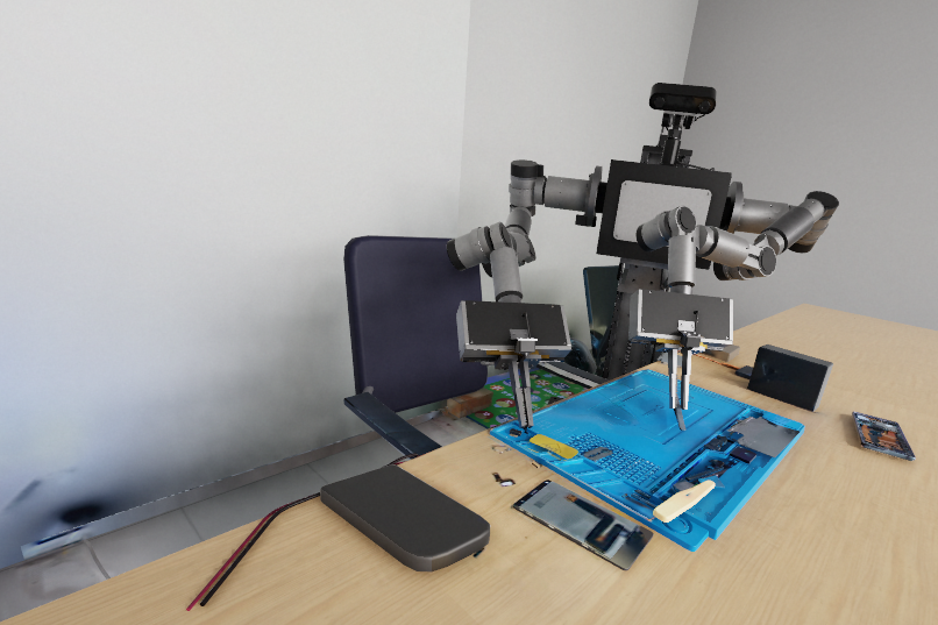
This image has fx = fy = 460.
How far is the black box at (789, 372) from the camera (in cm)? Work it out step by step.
Physical span ≈ 9.8 cm
Edge pixels: (780, 401), (797, 352)
Span in the image = √((797 - 780)² + (401 - 352)²) = 52 px
Depth = focal length × physical span / span in the image = 460 × 9.8 / 52 = 86.7 cm
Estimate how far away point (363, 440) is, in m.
1.937
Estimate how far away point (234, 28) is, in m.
1.227
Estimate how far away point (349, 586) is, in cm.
37.0
